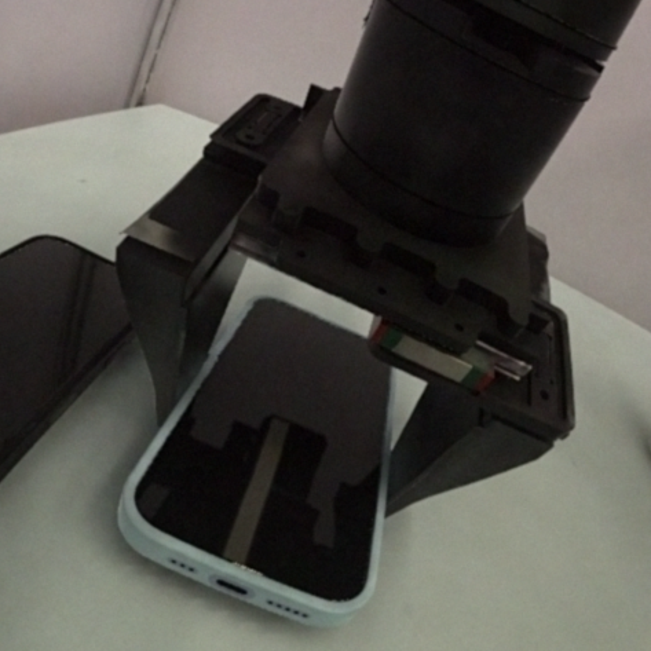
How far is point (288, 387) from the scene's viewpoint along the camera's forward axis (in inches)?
7.94

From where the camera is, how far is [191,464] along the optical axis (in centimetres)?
15.1

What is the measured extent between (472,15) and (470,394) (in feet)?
0.283

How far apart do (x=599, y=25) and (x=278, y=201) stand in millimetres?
81

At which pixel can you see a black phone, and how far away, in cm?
[54, 332], 18.8 cm

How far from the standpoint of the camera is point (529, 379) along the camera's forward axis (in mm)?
139

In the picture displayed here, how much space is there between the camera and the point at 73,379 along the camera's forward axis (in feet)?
0.565

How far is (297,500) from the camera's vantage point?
0.512 feet

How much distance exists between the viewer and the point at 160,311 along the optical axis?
13.9 centimetres

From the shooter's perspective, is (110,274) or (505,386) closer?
(505,386)

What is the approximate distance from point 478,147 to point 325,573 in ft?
0.374

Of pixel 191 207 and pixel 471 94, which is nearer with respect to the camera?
pixel 471 94

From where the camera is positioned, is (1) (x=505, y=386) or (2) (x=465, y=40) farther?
(1) (x=505, y=386)

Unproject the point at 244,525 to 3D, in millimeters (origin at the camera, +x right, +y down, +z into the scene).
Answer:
(-22, 55, 140)

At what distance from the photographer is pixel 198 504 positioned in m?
0.140

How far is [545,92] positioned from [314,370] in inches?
5.70

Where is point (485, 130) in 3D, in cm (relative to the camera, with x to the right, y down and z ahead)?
(3.5, -4.1, 10.7)

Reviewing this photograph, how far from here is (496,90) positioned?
100 mm
